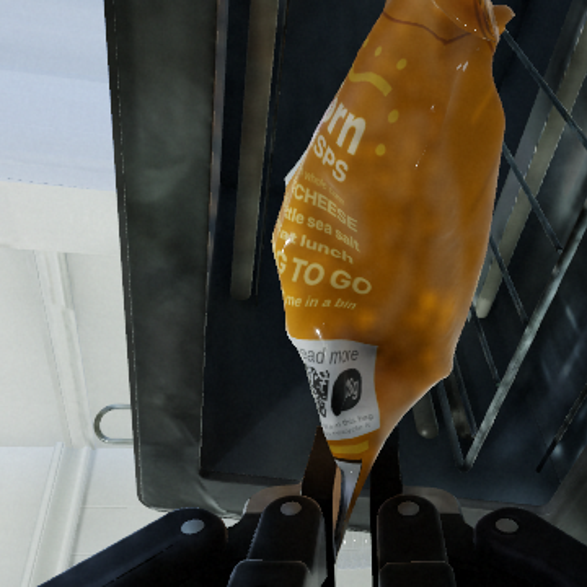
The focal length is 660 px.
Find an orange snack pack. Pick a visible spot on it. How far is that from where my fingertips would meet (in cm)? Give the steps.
Where the fingertips would meet: pixel (357, 459), depth ≈ 17.6 cm
Orange snack pack: pixel (405, 170), depth ≈ 10.6 cm
Forward = object depth - fingertip depth = 10.6 - 17.6 = -7.0 cm
Right of the fingertips ≈ 1.0 cm
Down from the fingertips ≈ -6.4 cm
Straight-line distance = √(forward² + right² + down²) = √((-7.0)² + 1.0² + (-6.4)²) = 9.5 cm
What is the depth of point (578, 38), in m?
0.24
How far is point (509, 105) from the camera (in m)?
0.35
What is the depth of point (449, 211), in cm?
11.3
